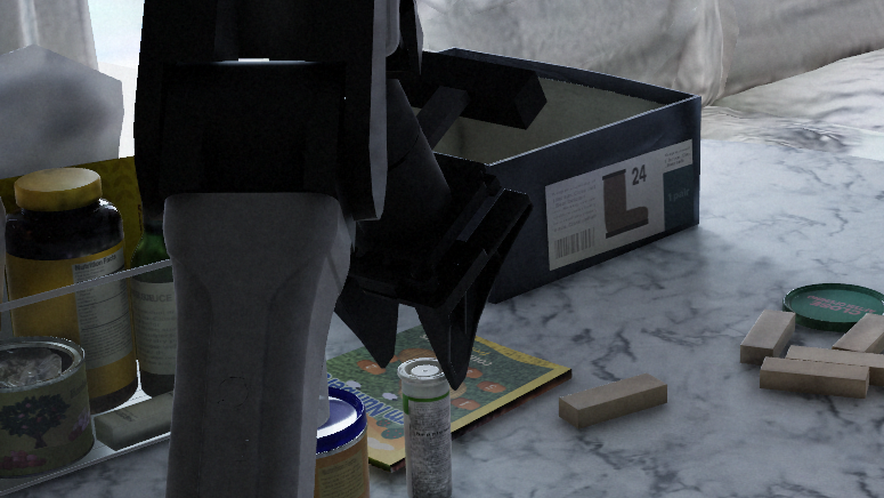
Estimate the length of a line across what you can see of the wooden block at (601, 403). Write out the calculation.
True size: about 8.0 cm
Edges: (559, 416), (667, 385)
Apparent size = sqrt((667 - 559)^2 + (416 - 385)^2) = 112 px
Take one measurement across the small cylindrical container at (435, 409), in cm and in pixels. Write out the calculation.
True size: about 2.9 cm
Edges: (405, 442), (451, 441)
Apparent size = sqrt((451 - 405)^2 + (442 - 441)^2) = 46 px
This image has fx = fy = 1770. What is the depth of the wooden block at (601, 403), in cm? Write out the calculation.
Distance from the camera = focal length * true size / apparent size = 1770 * 8.0 / 112 = 126.4 cm
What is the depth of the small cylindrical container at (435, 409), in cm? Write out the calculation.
Distance from the camera = focal length * true size / apparent size = 1770 * 2.9 / 46 = 111.6 cm
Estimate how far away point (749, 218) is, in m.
1.61
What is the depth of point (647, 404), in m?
1.23
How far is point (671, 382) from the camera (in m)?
1.28
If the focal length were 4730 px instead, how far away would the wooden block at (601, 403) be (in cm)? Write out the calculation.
Distance from the camera = focal length * true size / apparent size = 4730 * 8.0 / 112 = 337.9 cm
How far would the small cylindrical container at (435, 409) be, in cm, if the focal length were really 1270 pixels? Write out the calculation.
Distance from the camera = focal length * true size / apparent size = 1270 * 2.9 / 46 = 80.1 cm
